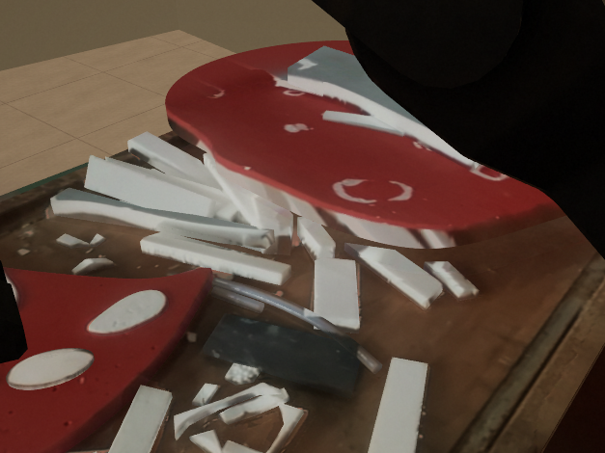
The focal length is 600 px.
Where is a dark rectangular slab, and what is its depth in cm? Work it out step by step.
Position in the image: (306, 360)
Opposite edges: (214, 330), (356, 374)
Span in the image = √((356 − 214)² + (374 − 330)²) = 149 px
Actual span ≈ 11.3 cm
Distance = focal length × actual span / span in the image = 600 × 11.3 / 149 = 45.5 cm
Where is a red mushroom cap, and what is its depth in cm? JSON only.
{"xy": [292, 149], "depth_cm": 54.1}
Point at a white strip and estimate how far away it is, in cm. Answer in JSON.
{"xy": [70, 199], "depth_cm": 57.0}
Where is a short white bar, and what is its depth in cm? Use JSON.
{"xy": [140, 421], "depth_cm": 38.7}
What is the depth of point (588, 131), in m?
0.159
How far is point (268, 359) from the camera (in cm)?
43.1
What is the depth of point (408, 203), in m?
0.477
